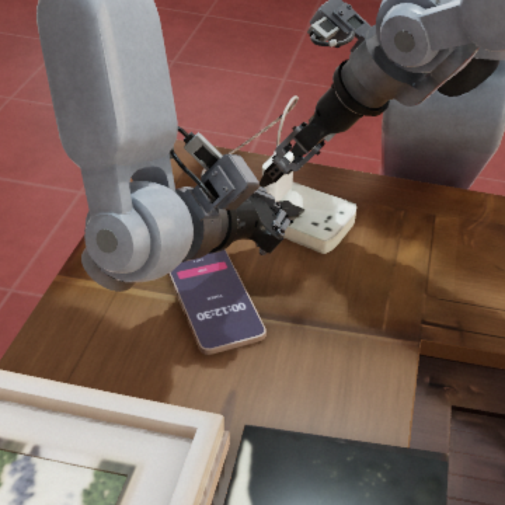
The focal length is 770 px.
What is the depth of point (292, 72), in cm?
276.4
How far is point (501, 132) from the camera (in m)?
1.059
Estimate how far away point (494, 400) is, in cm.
86.6
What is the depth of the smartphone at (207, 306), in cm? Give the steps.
True size ≈ 7.7 cm
Edge pixels: (185, 316), (246, 291)
Size in the image = √((246 - 185)² + (316 - 291)²) = 66 px
Distance = focal length × true size / size in the image = 770 × 7.7 / 66 = 89.8 cm
